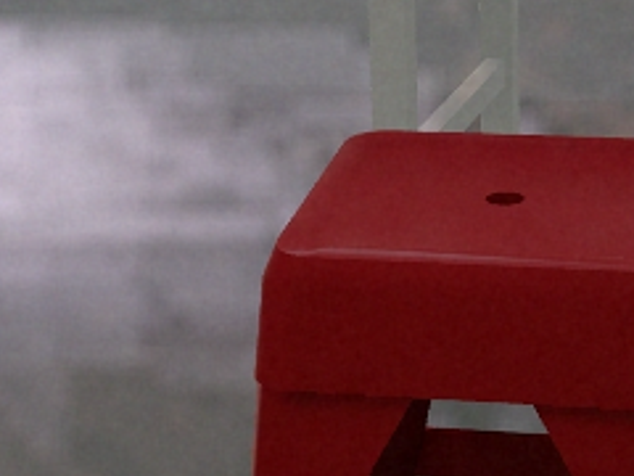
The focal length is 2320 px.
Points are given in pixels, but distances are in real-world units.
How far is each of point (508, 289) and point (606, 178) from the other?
0.646 ft

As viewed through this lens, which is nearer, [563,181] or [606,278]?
[606,278]

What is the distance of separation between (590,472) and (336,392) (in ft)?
0.572

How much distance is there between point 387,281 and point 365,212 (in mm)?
105

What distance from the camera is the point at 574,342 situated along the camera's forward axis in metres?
1.485

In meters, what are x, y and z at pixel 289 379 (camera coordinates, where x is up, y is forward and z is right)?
(-0.094, 1.536, -0.018)

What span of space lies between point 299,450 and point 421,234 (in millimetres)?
167

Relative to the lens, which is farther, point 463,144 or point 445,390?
point 463,144

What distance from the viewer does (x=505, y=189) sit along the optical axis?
5.379 feet

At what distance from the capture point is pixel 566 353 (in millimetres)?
1488

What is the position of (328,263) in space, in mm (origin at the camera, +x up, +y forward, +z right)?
(-16, 1515, 8)

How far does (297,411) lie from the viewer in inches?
60.84

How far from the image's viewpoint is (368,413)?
153.4 cm

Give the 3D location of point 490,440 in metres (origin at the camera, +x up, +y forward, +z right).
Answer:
(-0.163, 1.866, 0.140)

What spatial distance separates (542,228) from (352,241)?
0.129 meters

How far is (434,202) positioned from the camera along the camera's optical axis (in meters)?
1.617

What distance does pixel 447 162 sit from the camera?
169.7 centimetres

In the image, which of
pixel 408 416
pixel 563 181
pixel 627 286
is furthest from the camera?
pixel 408 416

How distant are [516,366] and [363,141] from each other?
0.300 meters

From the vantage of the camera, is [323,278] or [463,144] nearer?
[323,278]

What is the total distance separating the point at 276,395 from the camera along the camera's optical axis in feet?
5.072

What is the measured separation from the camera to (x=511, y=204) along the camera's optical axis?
160.8 centimetres

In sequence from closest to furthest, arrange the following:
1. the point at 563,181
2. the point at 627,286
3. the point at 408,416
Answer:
the point at 627,286 → the point at 563,181 → the point at 408,416
